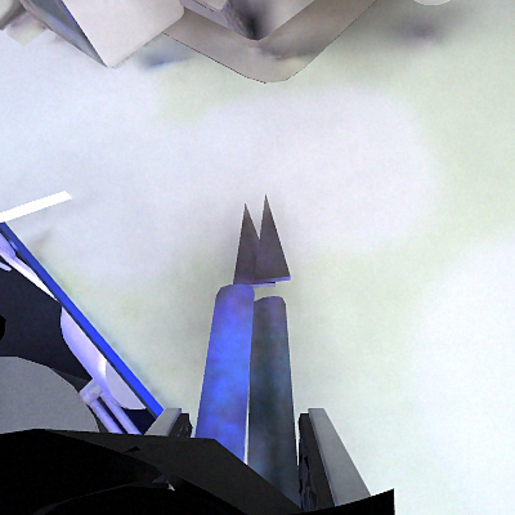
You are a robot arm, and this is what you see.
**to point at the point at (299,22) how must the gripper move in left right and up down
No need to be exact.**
You point straight at the point at (299,22) after moving 3 cm to the right and 19 cm up.

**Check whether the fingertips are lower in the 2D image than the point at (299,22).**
Yes.

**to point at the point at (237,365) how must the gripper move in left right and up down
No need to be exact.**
You point straight at the point at (237,365) after moving 0 cm to the left and 2 cm up.

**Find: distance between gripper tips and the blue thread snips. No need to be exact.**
Measured at the fingertips, my distance to the blue thread snips is 2 cm.

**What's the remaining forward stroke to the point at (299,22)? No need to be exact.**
Measured along the approach axis, the fingertips are short of the point at (299,22) by 16 cm.

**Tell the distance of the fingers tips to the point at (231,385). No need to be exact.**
Measured from the fingertips, the point at (231,385) is 2 cm away.

